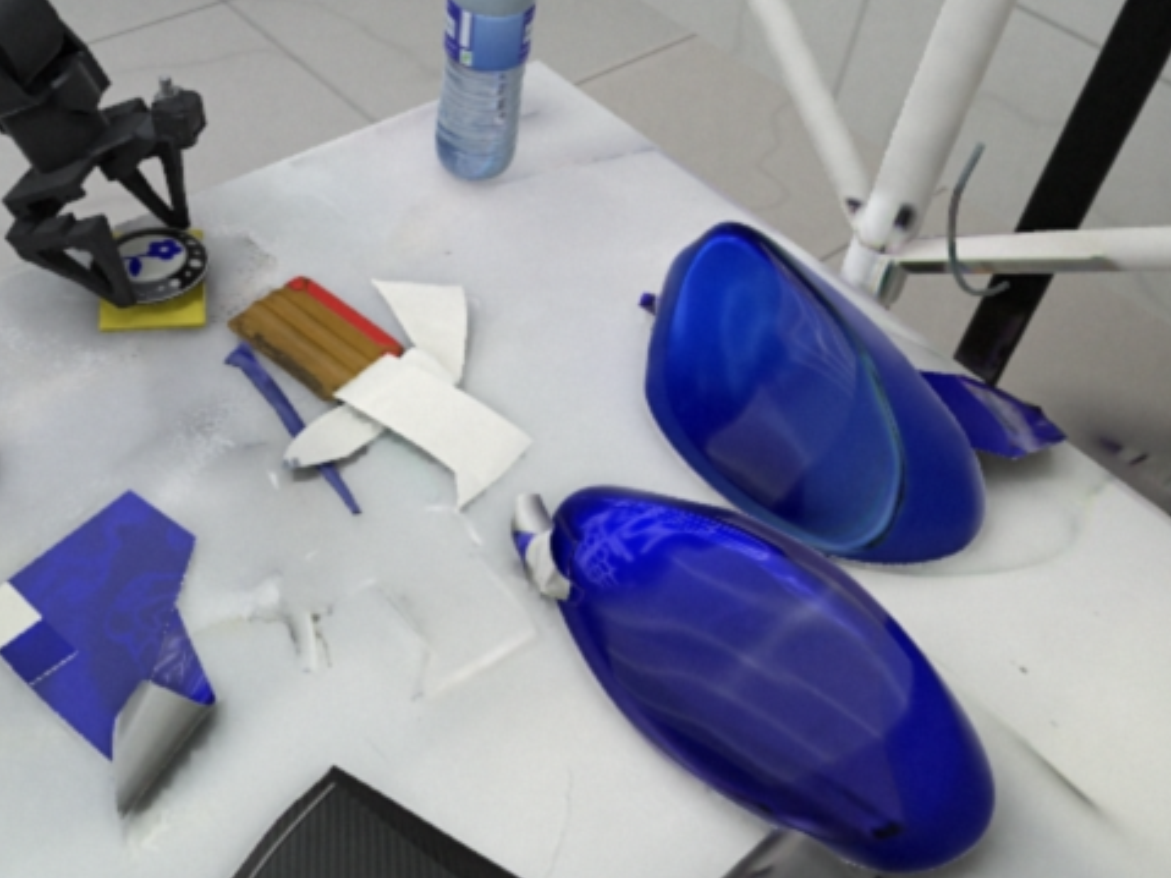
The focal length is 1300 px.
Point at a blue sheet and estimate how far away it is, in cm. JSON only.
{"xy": [113, 634], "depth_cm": 70.4}
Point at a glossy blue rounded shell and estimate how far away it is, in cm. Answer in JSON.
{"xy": [778, 380], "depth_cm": 79.0}
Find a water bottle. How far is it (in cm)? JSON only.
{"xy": [487, 59], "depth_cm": 93.7}
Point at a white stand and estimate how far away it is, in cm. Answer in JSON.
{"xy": [981, 6], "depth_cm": 85.0}
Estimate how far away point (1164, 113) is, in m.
1.936
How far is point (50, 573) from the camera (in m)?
0.729
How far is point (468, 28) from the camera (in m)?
0.925
